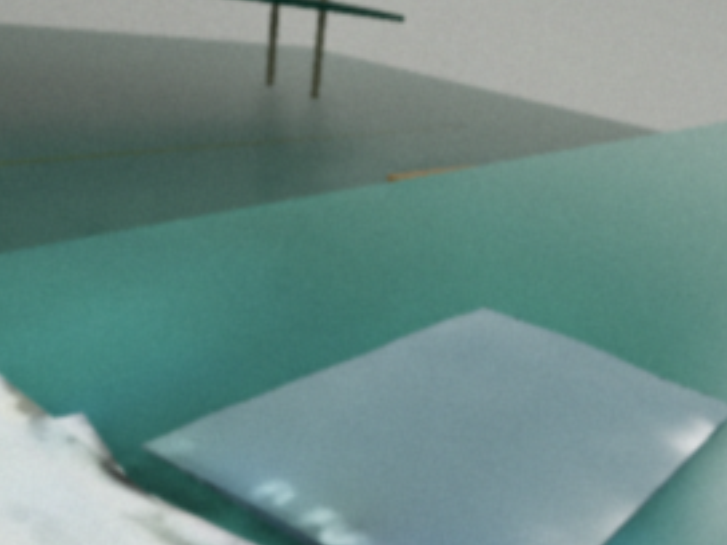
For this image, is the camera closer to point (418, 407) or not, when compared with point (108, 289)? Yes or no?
Yes
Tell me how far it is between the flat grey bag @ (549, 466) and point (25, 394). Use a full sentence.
A string stretched from the flat grey bag @ (549, 466) to point (25, 394) would measure 0.180 m.
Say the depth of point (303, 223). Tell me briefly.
The range from the camera to point (303, 223) is 0.505 m.
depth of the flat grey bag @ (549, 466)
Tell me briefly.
The depth at the flat grey bag @ (549, 466) is 0.253 m.
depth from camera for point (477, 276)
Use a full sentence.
From the viewpoint of this photo, point (477, 276) is 0.449 m away.
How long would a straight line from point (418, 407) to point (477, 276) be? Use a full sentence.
Measured in 3D, the distance from point (418, 407) to point (477, 276) is 0.180 m.
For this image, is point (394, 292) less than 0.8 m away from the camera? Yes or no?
Yes
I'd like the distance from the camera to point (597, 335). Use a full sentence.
The estimated depth of point (597, 335) from the camera is 0.385 m.
